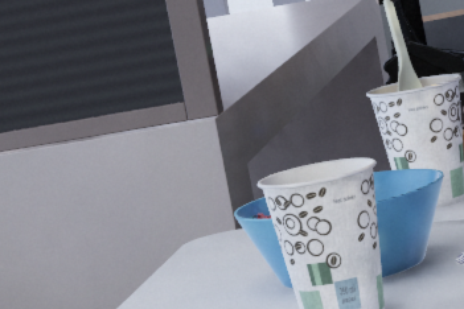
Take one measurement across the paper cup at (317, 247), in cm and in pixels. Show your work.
Physical size: about 7.1 cm
Opposite edges: (282, 255), (377, 236)
Apparent size = sqrt((377 - 282)^2 + (255 - 236)^2) = 97 px
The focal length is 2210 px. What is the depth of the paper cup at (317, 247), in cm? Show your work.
Depth = focal length * physical size / apparent size = 2210 * 7.1 / 97 = 161.8 cm
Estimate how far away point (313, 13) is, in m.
3.756
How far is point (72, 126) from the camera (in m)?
2.518
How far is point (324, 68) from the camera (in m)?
3.313
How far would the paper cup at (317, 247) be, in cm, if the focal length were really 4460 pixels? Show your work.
Depth = focal length * physical size / apparent size = 4460 * 7.1 / 97 = 326.5 cm
